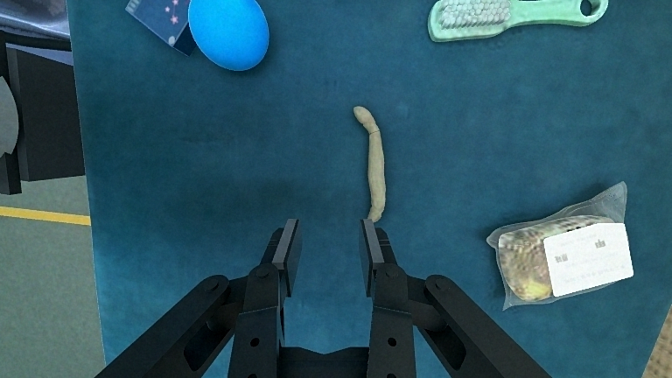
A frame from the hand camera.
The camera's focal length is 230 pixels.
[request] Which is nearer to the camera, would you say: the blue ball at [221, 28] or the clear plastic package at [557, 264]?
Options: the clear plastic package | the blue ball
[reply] the blue ball
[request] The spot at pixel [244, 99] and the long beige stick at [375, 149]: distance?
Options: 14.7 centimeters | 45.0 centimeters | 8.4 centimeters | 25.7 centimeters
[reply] 14.7 centimeters
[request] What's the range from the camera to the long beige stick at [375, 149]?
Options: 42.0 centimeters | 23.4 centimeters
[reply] 23.4 centimeters
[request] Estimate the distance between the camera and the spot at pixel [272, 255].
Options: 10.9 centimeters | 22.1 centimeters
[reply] 10.9 centimeters
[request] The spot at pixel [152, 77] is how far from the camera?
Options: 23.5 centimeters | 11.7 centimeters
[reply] 23.5 centimeters
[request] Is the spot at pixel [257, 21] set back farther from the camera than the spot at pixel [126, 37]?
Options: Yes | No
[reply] No
